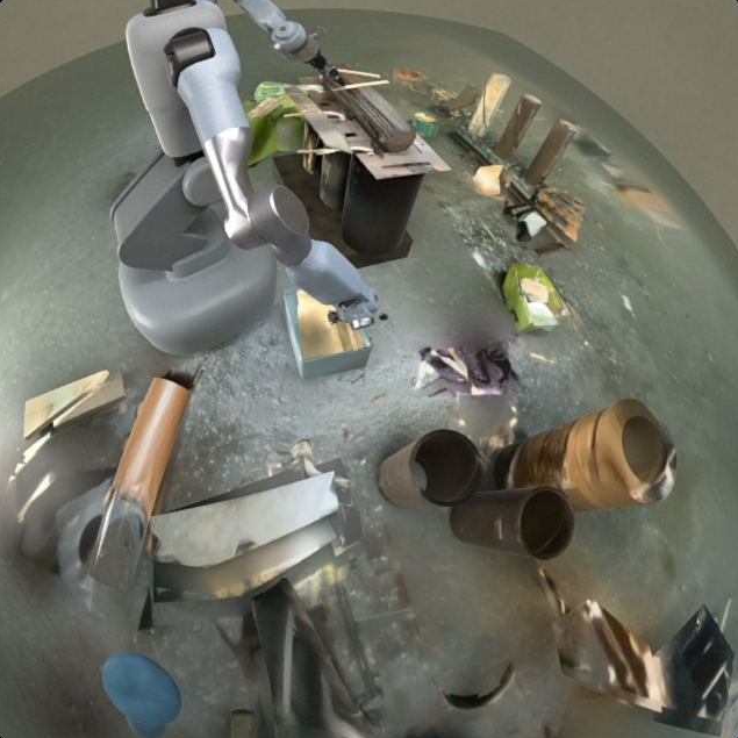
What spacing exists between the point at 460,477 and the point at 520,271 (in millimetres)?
1054

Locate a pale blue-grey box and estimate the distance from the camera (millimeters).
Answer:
(338, 365), 1192 millimeters

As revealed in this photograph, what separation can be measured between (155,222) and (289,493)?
843 mm

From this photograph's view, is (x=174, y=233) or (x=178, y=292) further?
(x=178, y=292)

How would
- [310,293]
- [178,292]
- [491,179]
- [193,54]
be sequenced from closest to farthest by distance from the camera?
[193,54] < [310,293] < [178,292] < [491,179]

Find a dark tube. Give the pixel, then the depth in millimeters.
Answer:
(458, 481), 890 millimeters

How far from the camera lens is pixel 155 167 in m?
0.776

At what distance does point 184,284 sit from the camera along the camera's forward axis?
1.008 meters

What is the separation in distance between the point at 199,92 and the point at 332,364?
2.904ft

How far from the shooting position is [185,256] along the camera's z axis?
0.958m

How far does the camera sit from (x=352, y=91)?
1.011m

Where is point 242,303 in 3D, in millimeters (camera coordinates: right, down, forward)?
(-398, -205, 1069)

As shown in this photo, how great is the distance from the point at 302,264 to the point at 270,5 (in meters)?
0.841

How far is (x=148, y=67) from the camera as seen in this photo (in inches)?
16.87

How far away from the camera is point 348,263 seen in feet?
2.402

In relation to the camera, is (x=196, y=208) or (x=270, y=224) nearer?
(x=270, y=224)

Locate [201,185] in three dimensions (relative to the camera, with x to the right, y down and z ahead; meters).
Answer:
(-0.419, -0.460, 0.752)

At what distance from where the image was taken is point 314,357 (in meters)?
1.097

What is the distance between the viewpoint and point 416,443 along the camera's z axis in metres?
0.792
